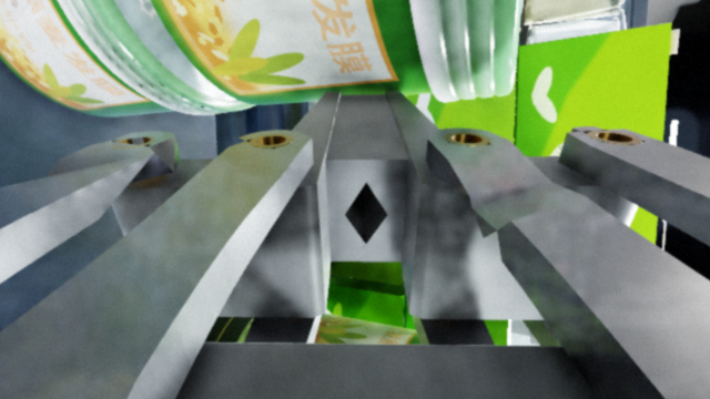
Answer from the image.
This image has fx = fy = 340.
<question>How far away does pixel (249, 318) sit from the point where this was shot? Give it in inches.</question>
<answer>Approx. 7.5 inches</answer>
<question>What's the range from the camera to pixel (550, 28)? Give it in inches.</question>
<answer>Approx. 55.0 inches</answer>
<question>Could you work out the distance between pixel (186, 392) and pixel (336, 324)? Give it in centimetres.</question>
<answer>Approx. 18.5 centimetres</answer>
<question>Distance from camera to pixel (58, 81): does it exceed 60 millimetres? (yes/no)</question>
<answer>Yes</answer>
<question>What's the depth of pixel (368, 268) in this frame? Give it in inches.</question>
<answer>Approx. 12.0 inches</answer>
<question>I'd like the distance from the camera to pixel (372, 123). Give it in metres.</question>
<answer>Approx. 0.075 metres</answer>
